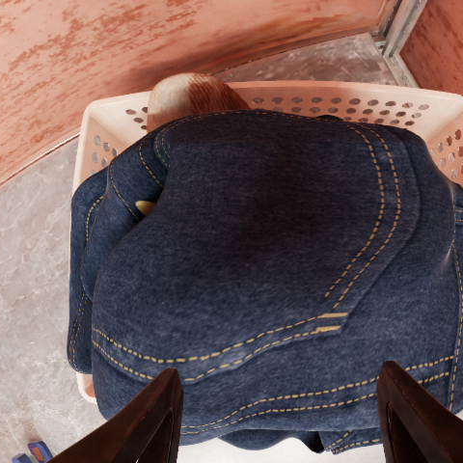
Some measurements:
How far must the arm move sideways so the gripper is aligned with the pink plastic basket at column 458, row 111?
Should be 0.164m right.
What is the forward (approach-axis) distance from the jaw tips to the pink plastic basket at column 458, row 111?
0.191m or so.
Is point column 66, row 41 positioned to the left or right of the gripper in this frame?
Should be left.
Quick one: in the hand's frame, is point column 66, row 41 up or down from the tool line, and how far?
Move the gripper 0.156m up.
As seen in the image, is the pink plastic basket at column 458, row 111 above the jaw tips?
Yes.
